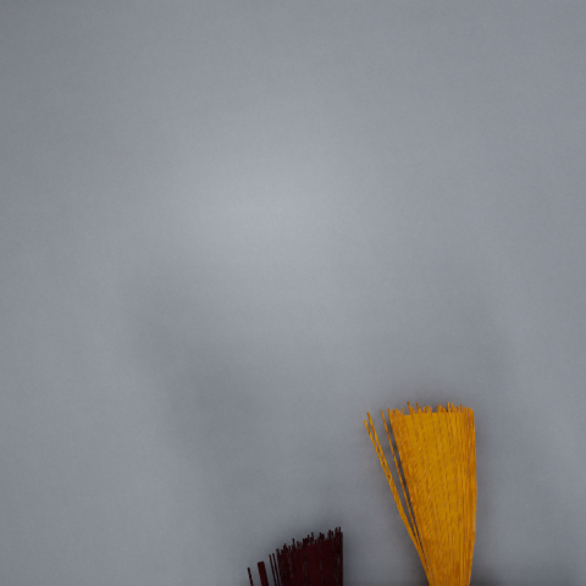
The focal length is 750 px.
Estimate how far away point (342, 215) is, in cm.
23.3
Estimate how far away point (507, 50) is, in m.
0.247
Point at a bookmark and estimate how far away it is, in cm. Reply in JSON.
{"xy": [438, 473], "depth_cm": 21.6}
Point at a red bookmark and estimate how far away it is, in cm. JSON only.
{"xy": [325, 558], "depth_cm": 21.1}
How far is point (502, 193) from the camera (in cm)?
23.9
